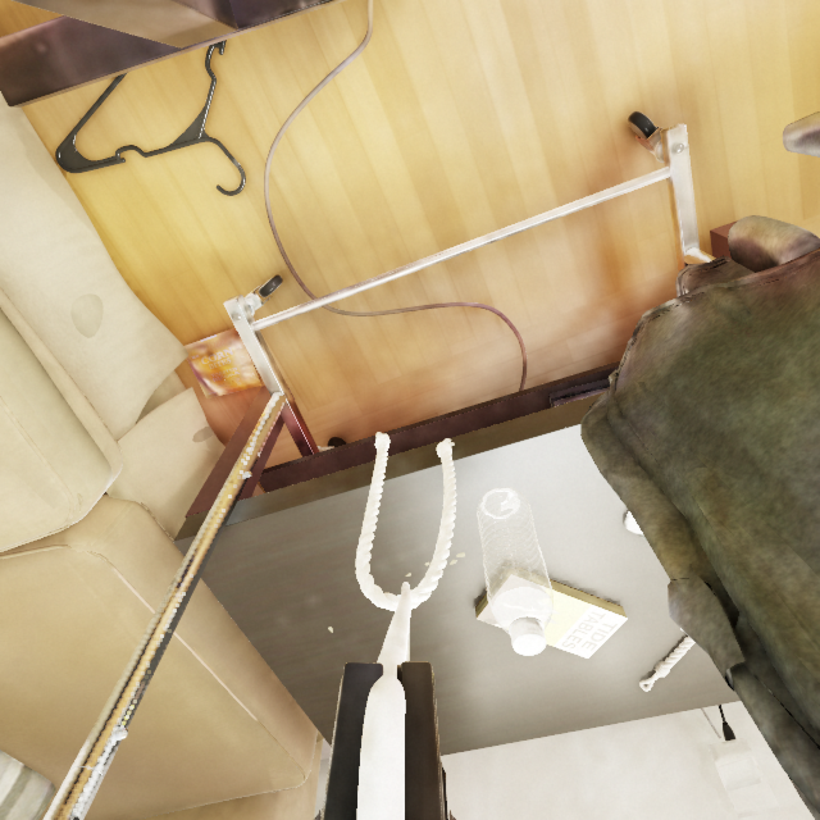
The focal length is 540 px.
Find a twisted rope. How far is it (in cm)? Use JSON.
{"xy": [365, 543], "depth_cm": 46.6}
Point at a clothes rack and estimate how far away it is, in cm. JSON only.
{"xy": [192, 564], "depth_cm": 58.5}
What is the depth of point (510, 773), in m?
1.236
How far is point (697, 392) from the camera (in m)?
0.418
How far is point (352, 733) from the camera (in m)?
0.082
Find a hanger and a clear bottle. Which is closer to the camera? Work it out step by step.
Hanger: at (71, 162), depth ≈ 89.0 cm
Clear bottle: at (520, 574), depth ≈ 50.4 cm
Compare the depths: 50.4 < 89.0
Closer: clear bottle
